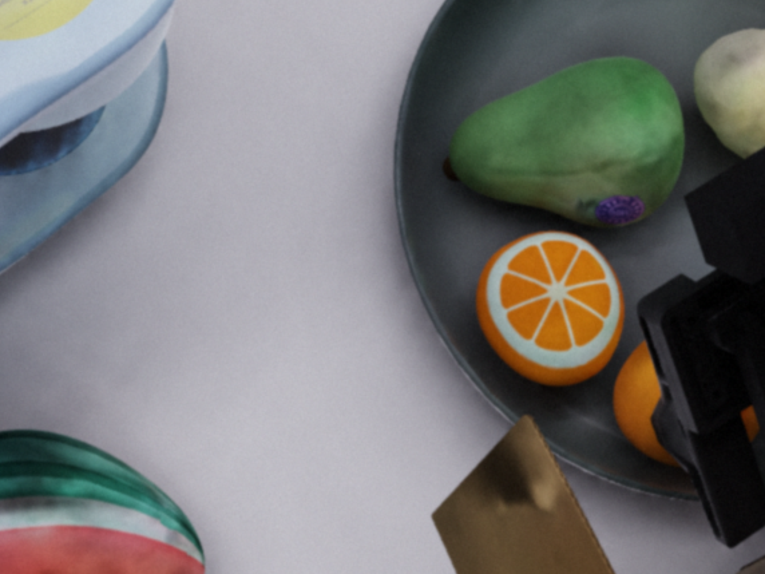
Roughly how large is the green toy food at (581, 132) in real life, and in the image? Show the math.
Real span ≈ 7.8 cm
Edge pixels: (484, 105), (682, 161)
Span in the image = √((682 - 484)² + (161 - 105)²) = 206 px
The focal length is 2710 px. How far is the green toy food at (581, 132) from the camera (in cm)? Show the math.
Distance = focal length × real span / span in the image = 2710 × 7.8 / 206 = 102.6 cm
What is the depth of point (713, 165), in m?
1.073
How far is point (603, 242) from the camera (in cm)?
105.8
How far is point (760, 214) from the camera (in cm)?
82.9
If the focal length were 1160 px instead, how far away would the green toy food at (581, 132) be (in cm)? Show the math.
Distance = focal length × real span / span in the image = 1160 × 7.8 / 206 = 43.9 cm
